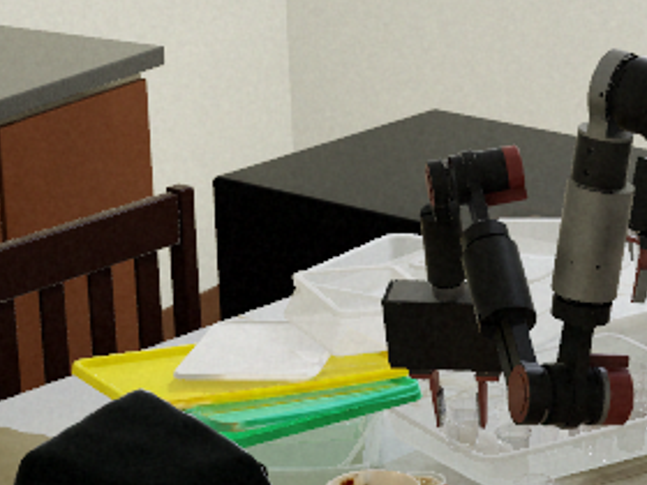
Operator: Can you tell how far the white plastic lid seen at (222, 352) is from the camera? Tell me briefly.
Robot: The range from the camera to the white plastic lid seen at (222, 352) is 3.5 m.
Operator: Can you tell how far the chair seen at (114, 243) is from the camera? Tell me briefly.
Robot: The range from the camera to the chair seen at (114, 243) is 3.9 m.
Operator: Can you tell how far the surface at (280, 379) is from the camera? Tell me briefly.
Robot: The range from the camera to the surface at (280, 379) is 3.4 m.
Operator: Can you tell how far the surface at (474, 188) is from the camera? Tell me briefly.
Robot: The range from the camera to the surface at (474, 188) is 3.0 m.
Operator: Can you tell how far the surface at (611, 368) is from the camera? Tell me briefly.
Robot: The range from the camera to the surface at (611, 368) is 2.9 m.
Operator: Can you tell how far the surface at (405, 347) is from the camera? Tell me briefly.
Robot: The range from the camera to the surface at (405, 347) is 3.2 m.
